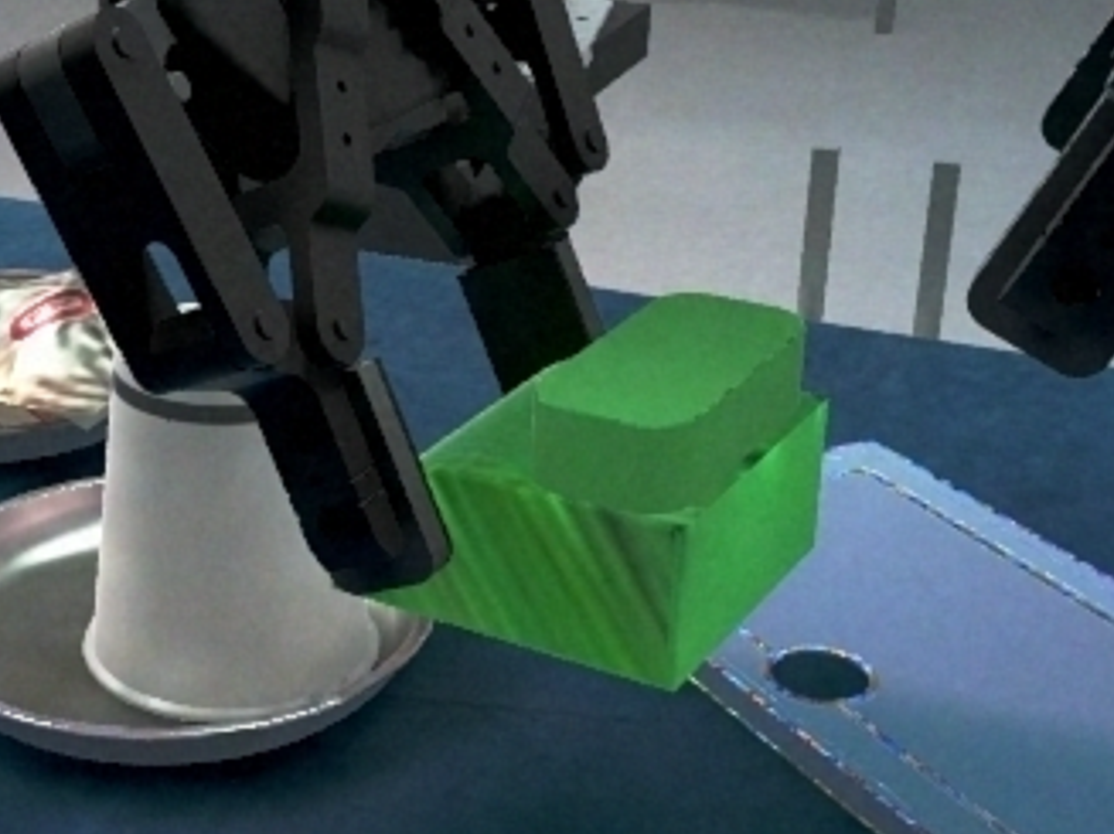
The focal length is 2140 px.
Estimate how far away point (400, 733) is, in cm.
51.1
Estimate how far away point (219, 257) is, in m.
0.32
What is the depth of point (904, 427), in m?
0.67
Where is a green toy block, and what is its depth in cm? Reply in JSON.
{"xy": [700, 505], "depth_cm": 33.5}
